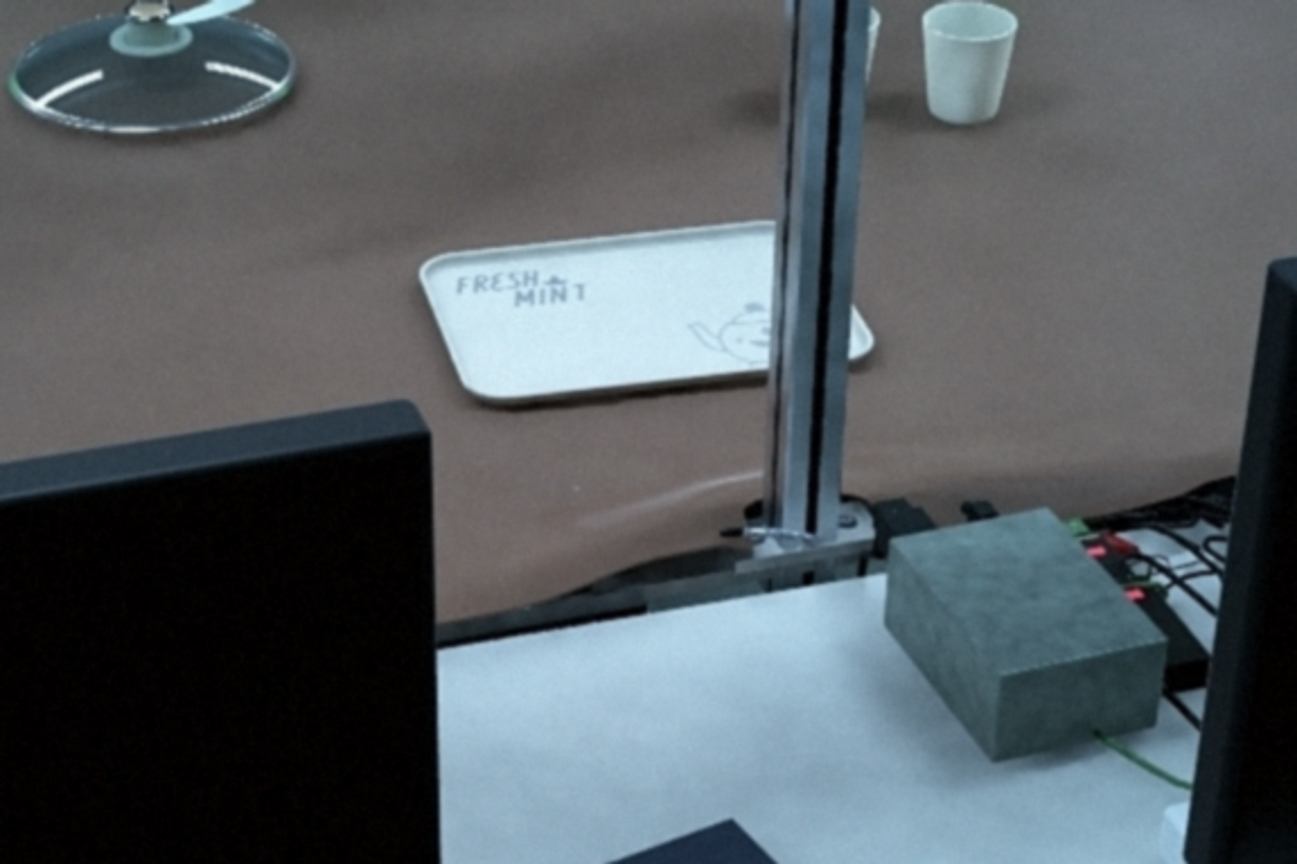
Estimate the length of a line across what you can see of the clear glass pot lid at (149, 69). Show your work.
Physical size ≈ 24.2 cm
Edges: (11, 69), (297, 69)
Size in pixels = 297 - 11 = 286 px
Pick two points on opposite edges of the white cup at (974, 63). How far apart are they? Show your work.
Physical size ≈ 6.8 cm
Edges: (925, 63), (1007, 63)
Size in pixels = 1007 - 925 = 82 px
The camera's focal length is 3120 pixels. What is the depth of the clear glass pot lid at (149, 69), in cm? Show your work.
Depth = focal length * physical size / size in pixels = 3120 * 24.2 / 286 = 264.0 cm
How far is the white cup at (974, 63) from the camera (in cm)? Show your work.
Depth = focal length * physical size / size in pixels = 3120 * 6.8 / 82 = 258.7 cm
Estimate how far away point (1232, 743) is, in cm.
152.9
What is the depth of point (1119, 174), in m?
2.52
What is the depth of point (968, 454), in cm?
214.0
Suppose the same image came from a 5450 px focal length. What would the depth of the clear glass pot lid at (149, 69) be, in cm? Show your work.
Depth = focal length * physical size / size in pixels = 5450 * 24.2 / 286 = 461.2 cm
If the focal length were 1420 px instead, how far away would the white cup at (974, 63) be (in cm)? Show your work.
Depth = focal length * physical size / size in pixels = 1420 * 6.8 / 82 = 117.8 cm
